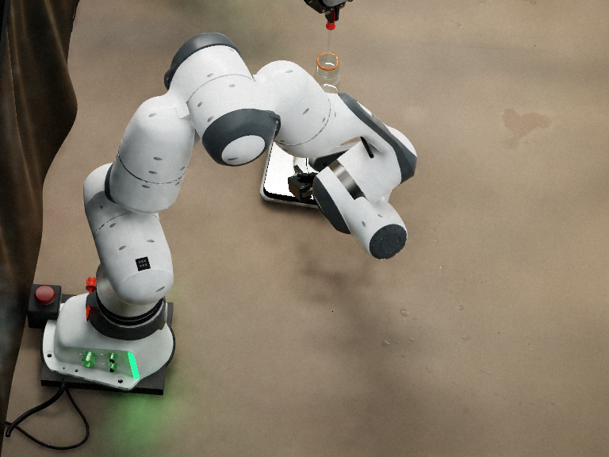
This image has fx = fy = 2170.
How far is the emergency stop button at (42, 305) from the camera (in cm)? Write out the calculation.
Physical size ≈ 5.6 cm
Endpoints: (27, 305), (60, 307)
Size in pixels = sqrt((60 - 27)^2 + (307 - 305)^2) = 33 px
Distance = focal length * physical size / size in pixels = 2170 * 5.6 / 33 = 368.2 cm
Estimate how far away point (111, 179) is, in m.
3.359
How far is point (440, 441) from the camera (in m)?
3.696
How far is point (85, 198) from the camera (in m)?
3.495
